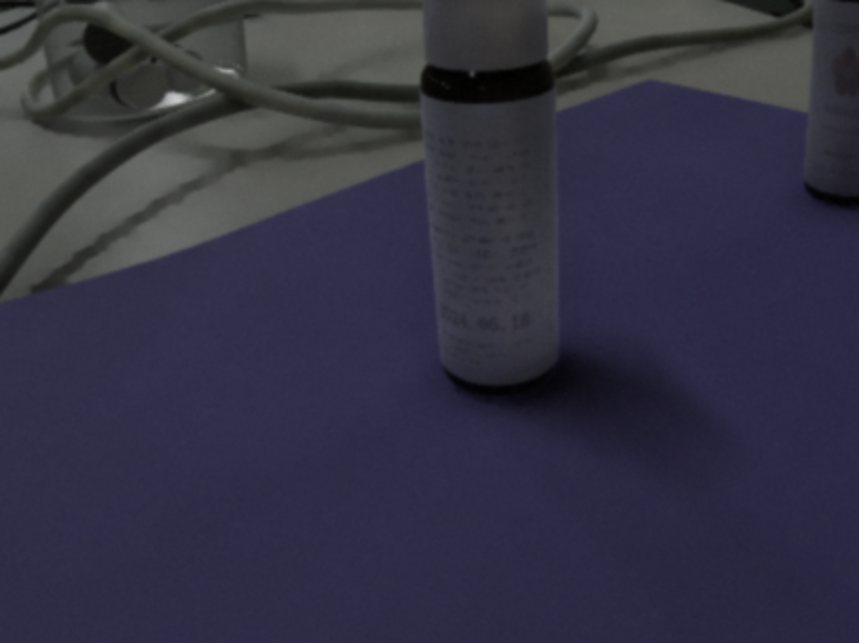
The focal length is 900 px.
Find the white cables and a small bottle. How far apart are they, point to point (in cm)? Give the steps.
White cables: at (128, 60), depth ≈ 34.5 cm
Small bottle: at (489, 282), depth ≈ 16.0 cm
Difference in the image plane ≈ 18.3 cm
Depth difference = 34.5 - 16.0 = 18.5 cm
Distance = √(difference in the image plane² + depth difference²) = √(18.3² + 18.5²) = 26.0 cm
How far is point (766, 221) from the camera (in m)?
0.243
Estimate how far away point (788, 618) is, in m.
0.118
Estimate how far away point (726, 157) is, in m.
0.289
